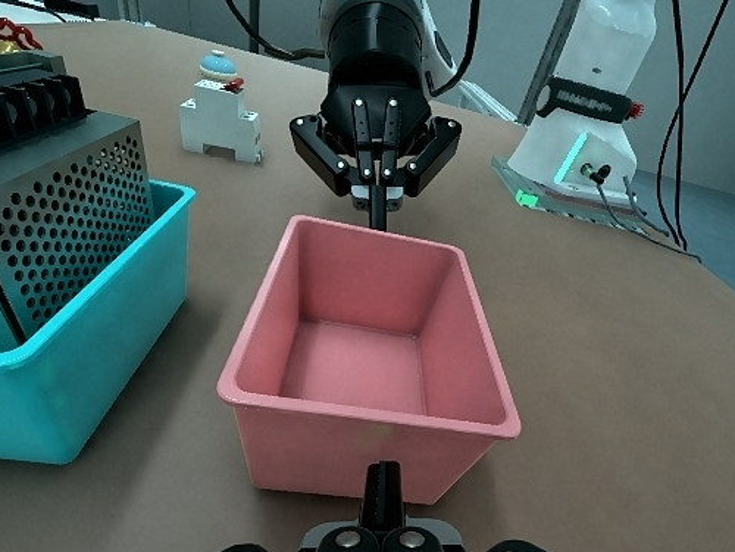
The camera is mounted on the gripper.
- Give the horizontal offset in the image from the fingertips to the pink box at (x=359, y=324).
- Should be 2.0 centimeters left.
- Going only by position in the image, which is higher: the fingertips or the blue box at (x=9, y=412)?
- The blue box at (x=9, y=412) is higher in the image.
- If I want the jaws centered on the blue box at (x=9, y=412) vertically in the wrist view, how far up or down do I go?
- Estimate: 2.0 centimeters up.
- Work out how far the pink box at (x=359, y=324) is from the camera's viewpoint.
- The pink box at (x=359, y=324) sits about 27.3 centimeters away.
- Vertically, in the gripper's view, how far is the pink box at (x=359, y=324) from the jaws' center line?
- Estimate: 4.0 centimeters up.
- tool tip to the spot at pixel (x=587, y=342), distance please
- Around 27.6 centimeters, I'd say.
